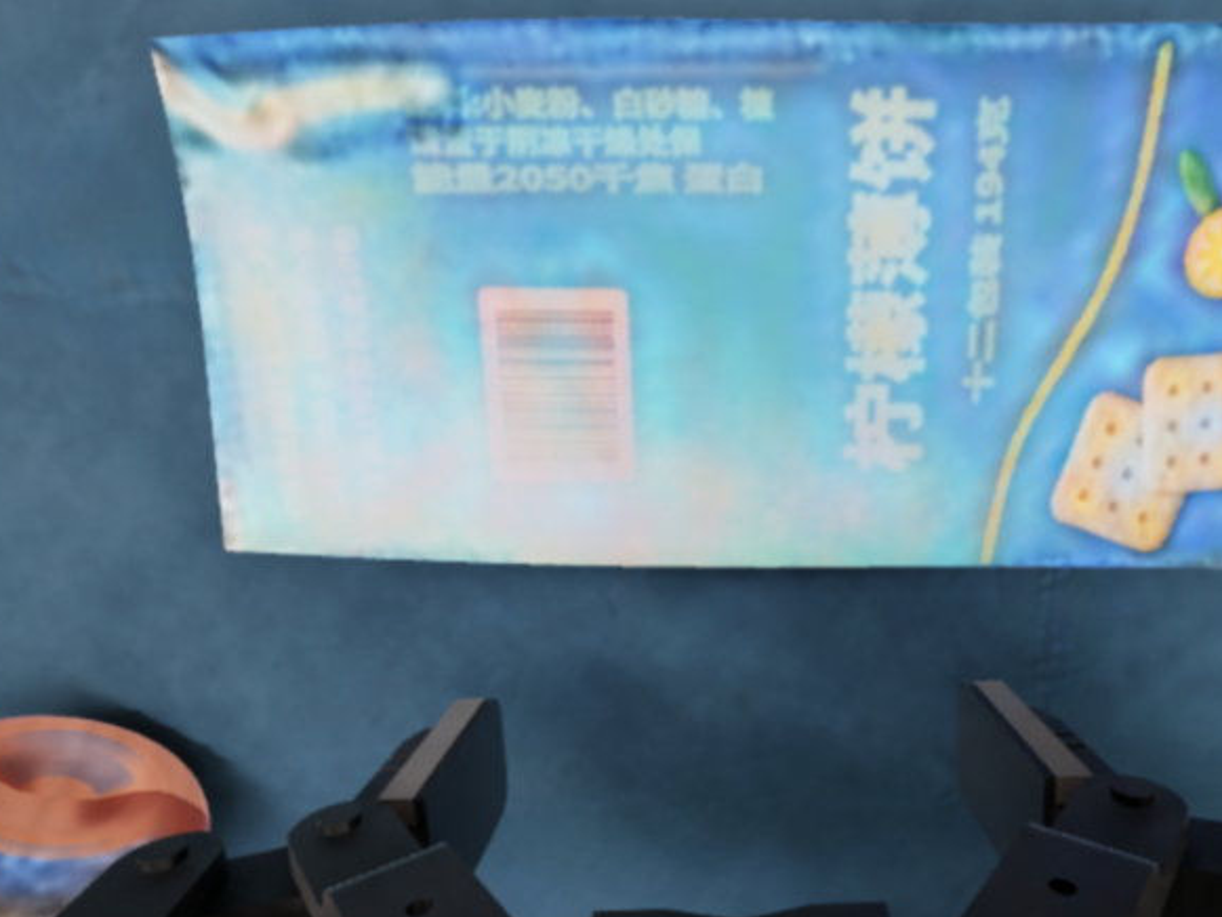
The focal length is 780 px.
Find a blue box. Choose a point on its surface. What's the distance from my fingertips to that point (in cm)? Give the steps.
Where the fingertips would meet: pixel (728, 727), depth ~ 14.8 cm
Blue box: pixel (869, 354), depth ~ 14.8 cm
Ahead = object depth - fingertip depth = 14.8 - 14.8 = 0.0 cm
Right of the fingertips ~ 2.7 cm
Down from the fingertips ~ -7.1 cm
Total distance = sqrt(ahead**2 + right**2 + down**2) = sqrt(0.0**2 + 2.7**2 + (-7.1)**2) = 7.6 cm
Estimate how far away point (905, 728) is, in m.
0.20
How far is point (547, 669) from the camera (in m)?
0.20
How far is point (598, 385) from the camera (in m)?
0.15
